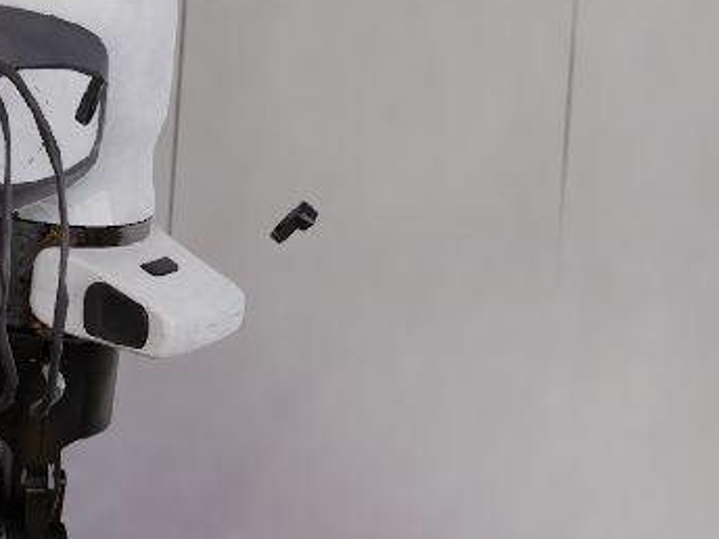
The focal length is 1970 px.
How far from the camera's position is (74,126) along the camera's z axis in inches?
29.95

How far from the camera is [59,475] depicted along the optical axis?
0.848 m

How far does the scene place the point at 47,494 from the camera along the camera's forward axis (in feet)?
2.767

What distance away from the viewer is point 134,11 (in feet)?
2.608

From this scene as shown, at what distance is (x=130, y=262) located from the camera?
32.33 inches
